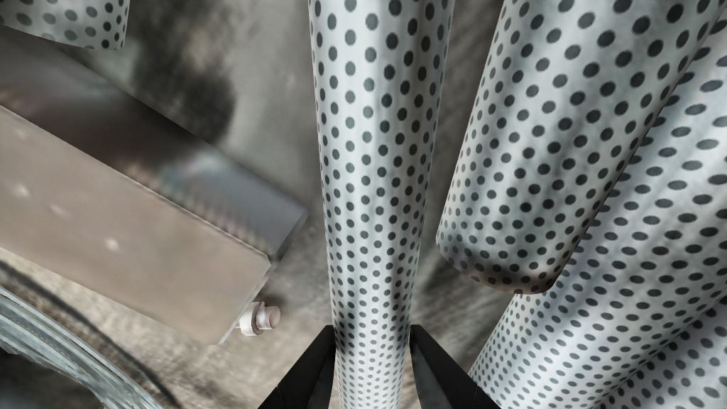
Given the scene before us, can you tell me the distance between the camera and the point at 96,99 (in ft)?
0.29

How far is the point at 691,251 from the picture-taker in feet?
0.21

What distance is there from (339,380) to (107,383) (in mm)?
240

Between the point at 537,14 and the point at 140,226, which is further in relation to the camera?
the point at 140,226

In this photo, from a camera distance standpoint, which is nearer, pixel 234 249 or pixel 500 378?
pixel 234 249

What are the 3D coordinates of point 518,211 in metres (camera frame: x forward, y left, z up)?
(0.065, -0.041, -0.002)

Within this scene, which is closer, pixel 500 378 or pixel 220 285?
pixel 220 285

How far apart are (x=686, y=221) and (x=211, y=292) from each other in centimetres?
14.4

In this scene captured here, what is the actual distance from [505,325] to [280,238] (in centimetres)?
10.6

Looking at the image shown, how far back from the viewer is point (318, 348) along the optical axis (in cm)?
8.7

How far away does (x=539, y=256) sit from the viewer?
0.225ft

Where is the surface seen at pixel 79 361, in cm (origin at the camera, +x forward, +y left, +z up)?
(19.5, 22.3, -12.3)

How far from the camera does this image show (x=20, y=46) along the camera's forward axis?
87 mm

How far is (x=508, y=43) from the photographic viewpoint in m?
0.06

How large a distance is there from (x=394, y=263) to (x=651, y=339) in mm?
82

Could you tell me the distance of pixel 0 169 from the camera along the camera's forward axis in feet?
0.25

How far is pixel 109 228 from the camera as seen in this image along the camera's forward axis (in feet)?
0.27
